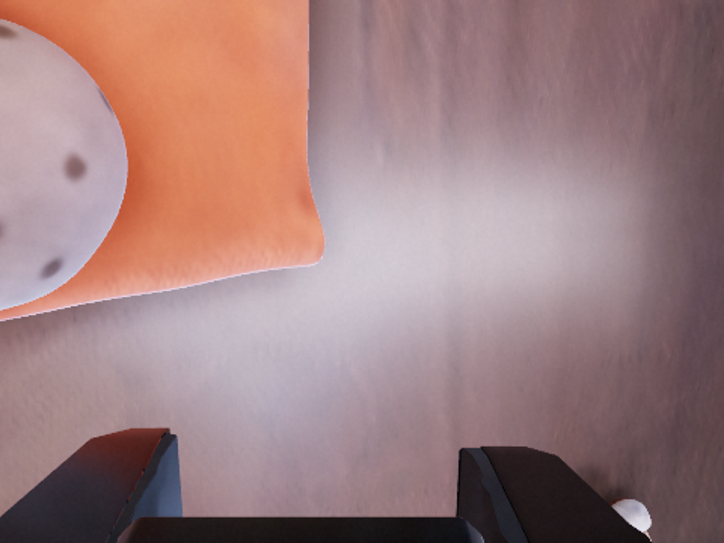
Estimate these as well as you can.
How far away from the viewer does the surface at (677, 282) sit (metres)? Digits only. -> 0.267
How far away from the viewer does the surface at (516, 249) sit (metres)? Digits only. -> 0.231
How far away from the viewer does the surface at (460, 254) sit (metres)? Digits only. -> 0.222
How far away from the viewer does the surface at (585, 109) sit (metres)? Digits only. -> 0.226
